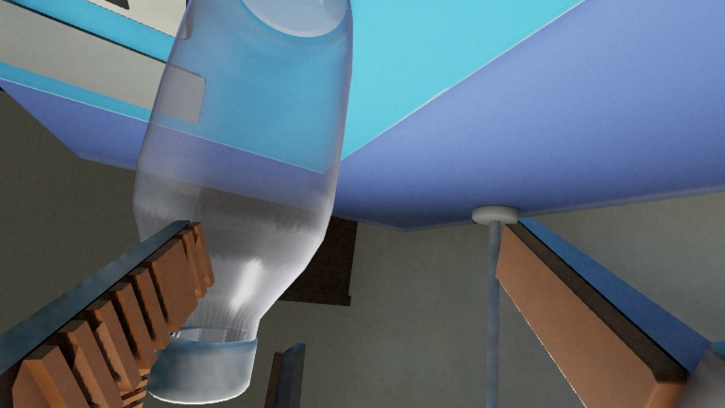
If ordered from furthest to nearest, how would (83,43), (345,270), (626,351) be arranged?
(345,270) > (83,43) > (626,351)

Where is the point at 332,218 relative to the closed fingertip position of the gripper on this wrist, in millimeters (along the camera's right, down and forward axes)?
(-88, 34, 845)

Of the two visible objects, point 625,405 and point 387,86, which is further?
point 387,86

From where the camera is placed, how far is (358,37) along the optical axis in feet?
0.51

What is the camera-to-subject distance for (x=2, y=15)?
0.17 meters

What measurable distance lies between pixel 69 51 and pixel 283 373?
23.8 cm

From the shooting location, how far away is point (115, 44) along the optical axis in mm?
182

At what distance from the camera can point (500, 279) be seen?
7.0 centimetres

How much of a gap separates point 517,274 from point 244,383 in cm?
8.9

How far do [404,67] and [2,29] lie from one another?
23.7 centimetres

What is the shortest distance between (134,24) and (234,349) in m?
0.18

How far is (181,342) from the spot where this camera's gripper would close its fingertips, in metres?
0.06

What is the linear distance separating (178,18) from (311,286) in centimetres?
77.7

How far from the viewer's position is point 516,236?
2.45 inches

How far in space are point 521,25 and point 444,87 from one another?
5.4cm

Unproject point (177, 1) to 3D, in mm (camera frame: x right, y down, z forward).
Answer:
(-84, -92, 138)

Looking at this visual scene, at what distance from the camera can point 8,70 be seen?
229mm

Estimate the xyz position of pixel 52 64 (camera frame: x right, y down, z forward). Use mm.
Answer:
(-209, -94, 203)

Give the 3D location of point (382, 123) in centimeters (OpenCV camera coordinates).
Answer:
(1.6, -6.3, 23.6)

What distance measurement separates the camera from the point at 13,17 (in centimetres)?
16.9

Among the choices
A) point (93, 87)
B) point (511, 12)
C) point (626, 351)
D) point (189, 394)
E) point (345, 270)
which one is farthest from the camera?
point (345, 270)

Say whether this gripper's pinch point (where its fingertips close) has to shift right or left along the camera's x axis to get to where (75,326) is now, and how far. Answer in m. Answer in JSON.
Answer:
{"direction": "left", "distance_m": 0.034}

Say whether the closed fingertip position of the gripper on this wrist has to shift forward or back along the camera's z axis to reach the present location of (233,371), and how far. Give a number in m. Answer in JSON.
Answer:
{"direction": "forward", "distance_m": 0.021}

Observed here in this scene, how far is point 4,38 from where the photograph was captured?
0.603 feet

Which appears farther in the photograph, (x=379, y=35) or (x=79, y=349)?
(x=379, y=35)

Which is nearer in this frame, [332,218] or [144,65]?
[144,65]

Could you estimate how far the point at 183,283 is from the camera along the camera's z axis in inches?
2.38
